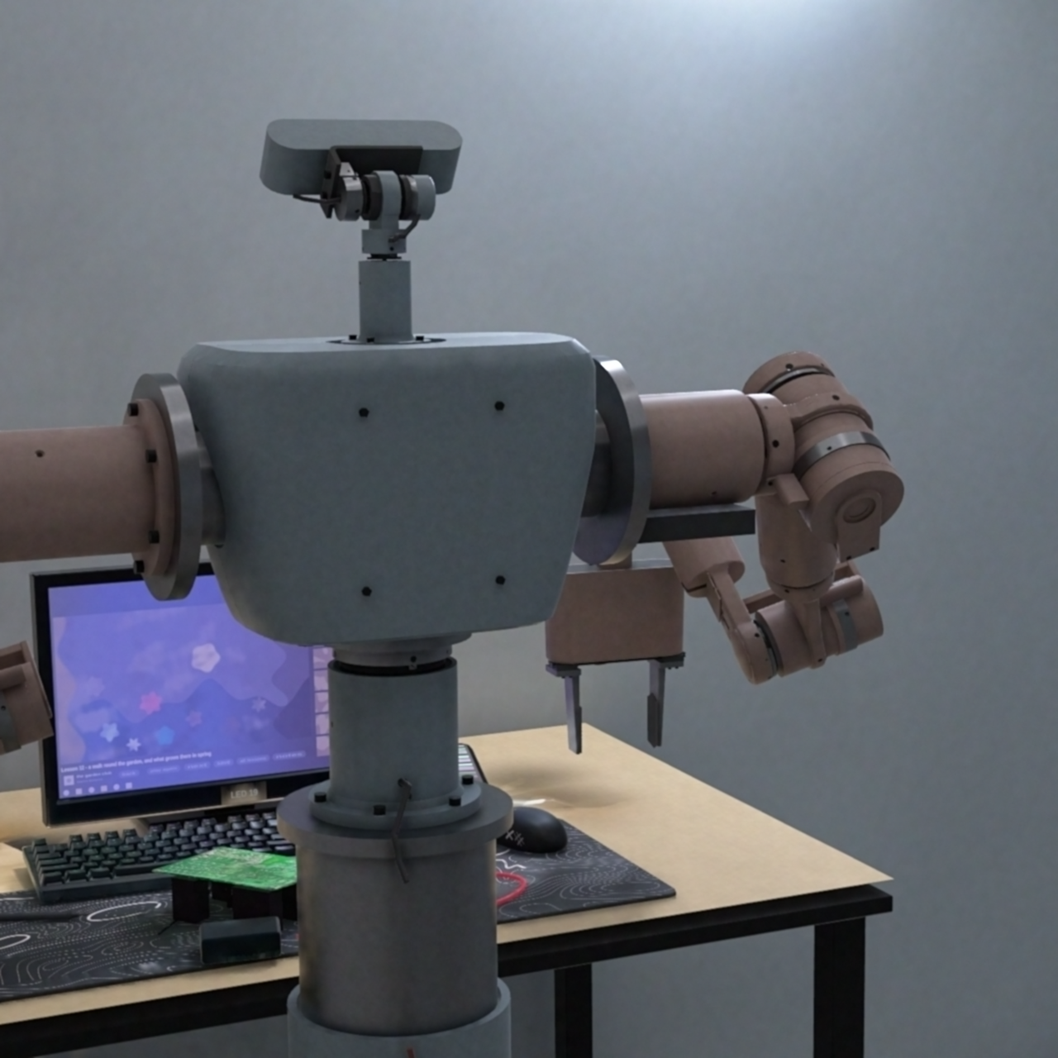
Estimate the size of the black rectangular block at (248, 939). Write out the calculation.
Real size ≈ 7.4 cm
Edges: (200, 944), (281, 936)
Size in the image = sqrt((281 - 200)^2 + (944 - 936)^2) = 81 px
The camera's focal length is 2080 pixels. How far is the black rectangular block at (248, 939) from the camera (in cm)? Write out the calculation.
Distance = focal length * real size / size in the image = 2080 * 7.4 / 81 = 190.0 cm
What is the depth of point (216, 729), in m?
2.295
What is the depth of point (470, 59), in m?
2.643
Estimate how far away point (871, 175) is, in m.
2.902
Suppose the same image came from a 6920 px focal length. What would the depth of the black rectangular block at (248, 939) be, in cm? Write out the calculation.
Distance = focal length * real size / size in the image = 6920 * 7.4 / 81 = 632.2 cm
